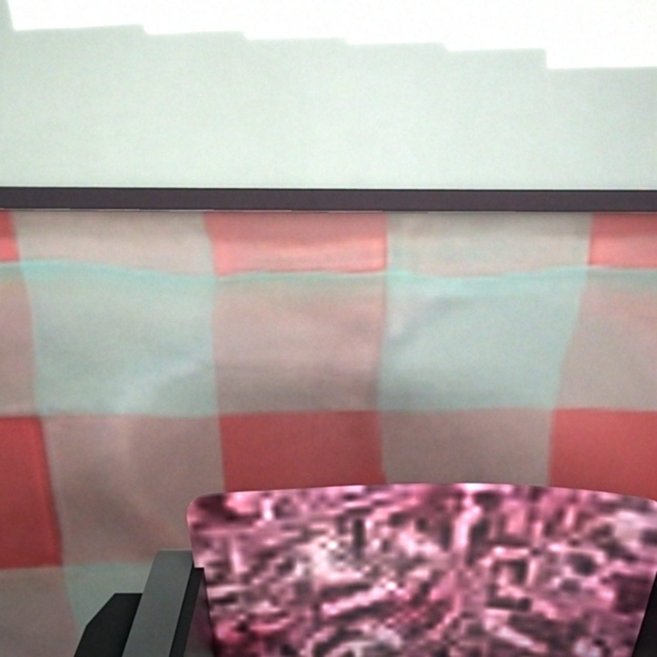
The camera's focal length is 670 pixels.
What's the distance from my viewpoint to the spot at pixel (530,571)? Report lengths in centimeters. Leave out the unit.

8.5

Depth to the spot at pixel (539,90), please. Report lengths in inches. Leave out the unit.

5.2

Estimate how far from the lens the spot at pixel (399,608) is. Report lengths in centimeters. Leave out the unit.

8.9

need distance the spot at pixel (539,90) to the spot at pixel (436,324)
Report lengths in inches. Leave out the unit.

2.1

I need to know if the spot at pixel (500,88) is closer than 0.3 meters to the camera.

yes

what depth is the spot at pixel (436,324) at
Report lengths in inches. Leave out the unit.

5.9

